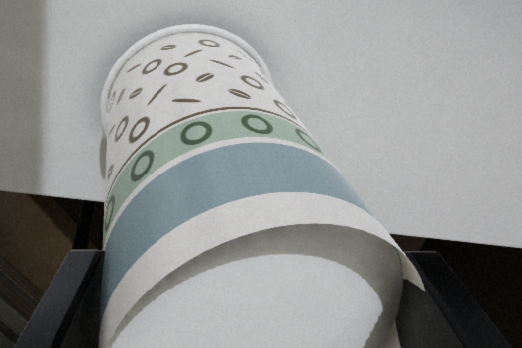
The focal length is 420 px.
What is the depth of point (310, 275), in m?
0.073
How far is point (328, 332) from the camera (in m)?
0.080
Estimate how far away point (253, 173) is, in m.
0.071
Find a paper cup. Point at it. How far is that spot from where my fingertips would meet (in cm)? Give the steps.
Where the fingertips would meet: at (250, 275), depth: about 8.9 cm
Paper cup: at (225, 295), depth: about 7.0 cm
Forward = object depth - fingertip depth = 7.0 - 8.9 = -1.9 cm
Right of the fingertips: about -0.5 cm
Down from the fingertips: about -0.4 cm
Distance = sqrt(forward^2 + right^2 + down^2) = sqrt((-1.9)^2 + (-0.5)^2 + (-0.4)^2) = 2.0 cm
